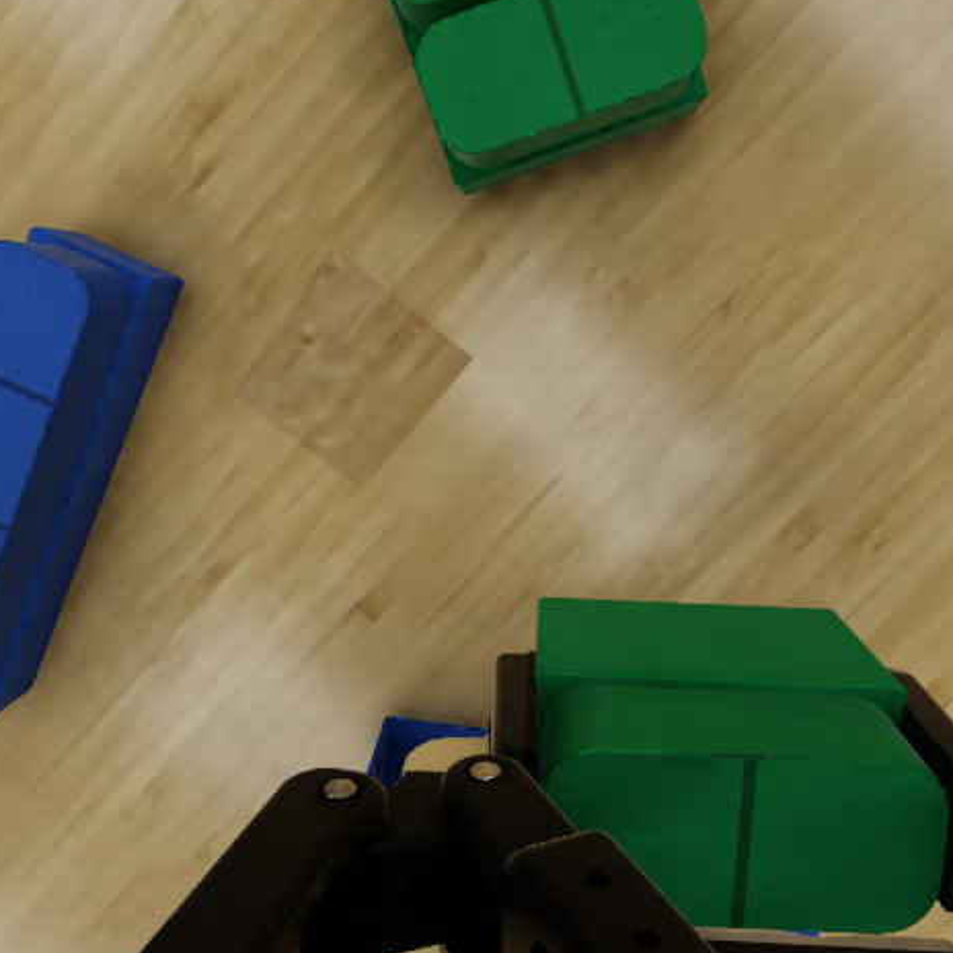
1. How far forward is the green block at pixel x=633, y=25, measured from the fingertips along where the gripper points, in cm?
~3.2 cm
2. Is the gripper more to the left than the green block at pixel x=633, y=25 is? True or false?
false
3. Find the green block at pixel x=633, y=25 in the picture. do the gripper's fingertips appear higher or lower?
lower
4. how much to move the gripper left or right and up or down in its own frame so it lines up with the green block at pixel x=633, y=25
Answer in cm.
left by 1.1 cm, up by 13.3 cm
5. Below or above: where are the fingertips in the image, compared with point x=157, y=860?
above
